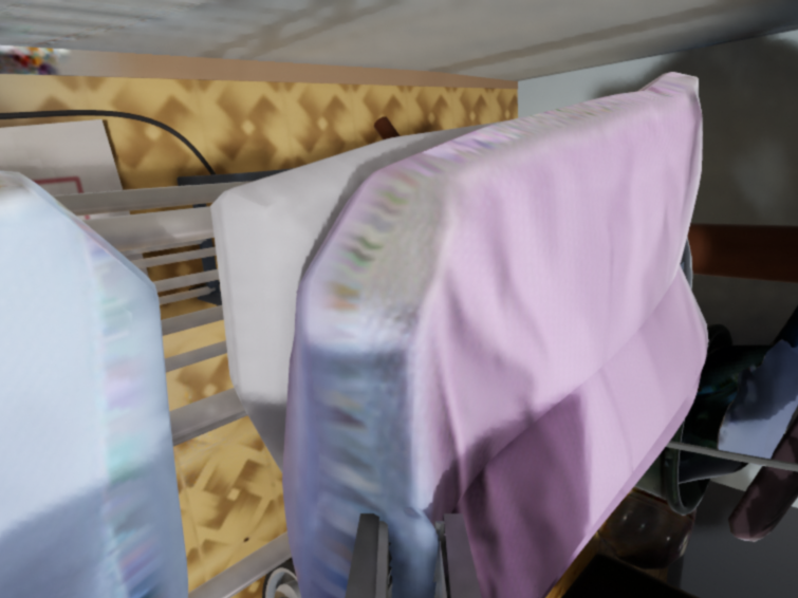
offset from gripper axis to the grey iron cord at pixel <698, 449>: Right by 23 cm, then down by 17 cm.
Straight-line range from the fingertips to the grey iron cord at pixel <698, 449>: 37 cm.
